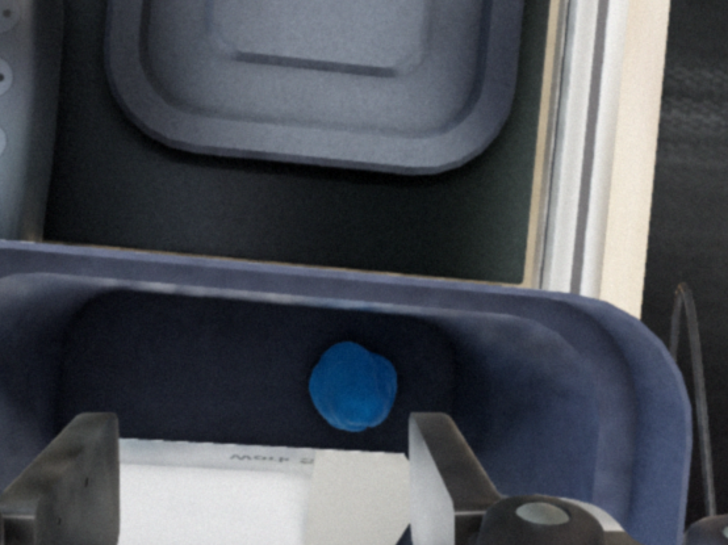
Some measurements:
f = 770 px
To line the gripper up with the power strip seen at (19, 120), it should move 17.2 centimeters left and 8.5 centimeters up.
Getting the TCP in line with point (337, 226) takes 2.8 centimeters right and 1.5 centimeters up.
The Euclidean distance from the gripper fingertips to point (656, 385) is 29.9 centimeters.
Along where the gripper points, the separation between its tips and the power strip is 35.5 centimeters.
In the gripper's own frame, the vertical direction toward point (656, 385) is down.
